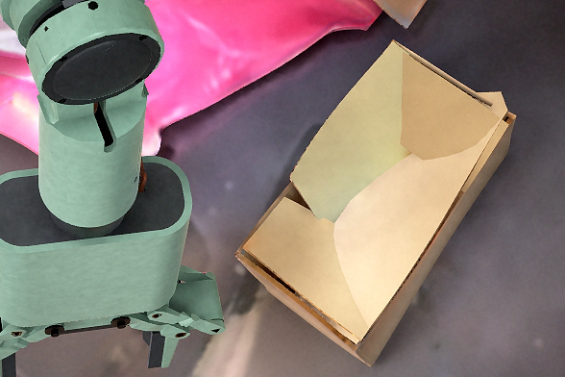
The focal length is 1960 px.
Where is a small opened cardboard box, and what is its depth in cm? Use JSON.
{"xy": [345, 272], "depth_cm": 117.7}
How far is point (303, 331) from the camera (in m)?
1.291
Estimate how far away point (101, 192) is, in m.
0.881
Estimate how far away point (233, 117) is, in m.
1.326
